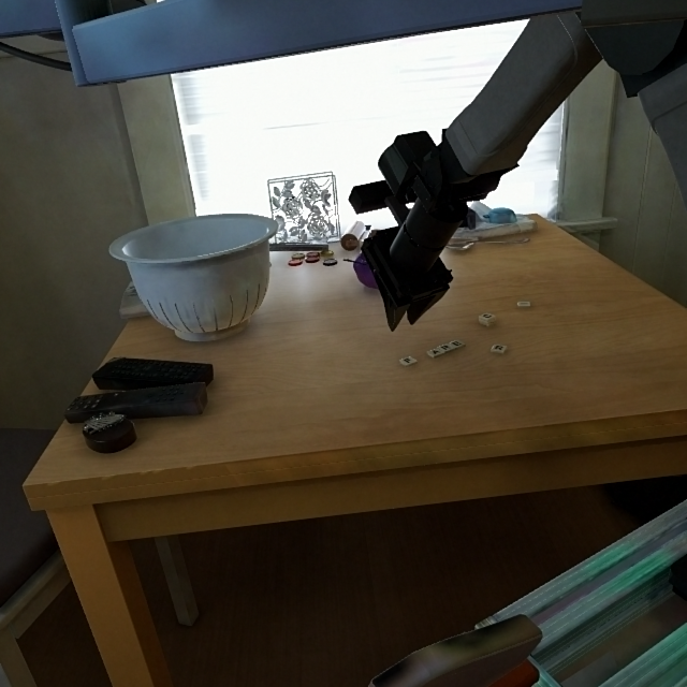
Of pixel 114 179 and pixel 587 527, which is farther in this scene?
pixel 587 527

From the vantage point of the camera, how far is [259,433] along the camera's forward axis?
71.5 cm

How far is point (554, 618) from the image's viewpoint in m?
0.41

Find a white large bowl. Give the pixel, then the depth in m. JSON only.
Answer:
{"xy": [177, 252], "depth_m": 1.060}

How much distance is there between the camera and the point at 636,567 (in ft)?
1.44

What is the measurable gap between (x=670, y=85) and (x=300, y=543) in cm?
141.6

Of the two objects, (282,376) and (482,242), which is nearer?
(282,376)

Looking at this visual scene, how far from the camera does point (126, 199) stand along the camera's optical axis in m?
1.46

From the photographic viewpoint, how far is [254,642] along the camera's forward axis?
4.340 ft

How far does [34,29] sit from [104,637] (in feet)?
2.43

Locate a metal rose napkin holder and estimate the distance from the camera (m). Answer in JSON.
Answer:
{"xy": [317, 236], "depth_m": 1.404}

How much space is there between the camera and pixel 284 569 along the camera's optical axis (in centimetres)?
150.6

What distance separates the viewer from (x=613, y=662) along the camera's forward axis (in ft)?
1.35

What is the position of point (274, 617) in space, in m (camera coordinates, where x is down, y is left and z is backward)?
(0.622, 0.157, -1.377)

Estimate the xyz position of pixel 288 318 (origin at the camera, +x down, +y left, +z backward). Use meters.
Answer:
(-0.043, 0.094, -1.027)

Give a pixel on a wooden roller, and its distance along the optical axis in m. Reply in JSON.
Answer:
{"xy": [351, 239], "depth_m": 1.333}

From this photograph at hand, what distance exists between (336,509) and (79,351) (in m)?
1.15

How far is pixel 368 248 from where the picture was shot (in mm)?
768

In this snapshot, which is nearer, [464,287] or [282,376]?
[282,376]

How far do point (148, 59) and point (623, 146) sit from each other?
151.3cm
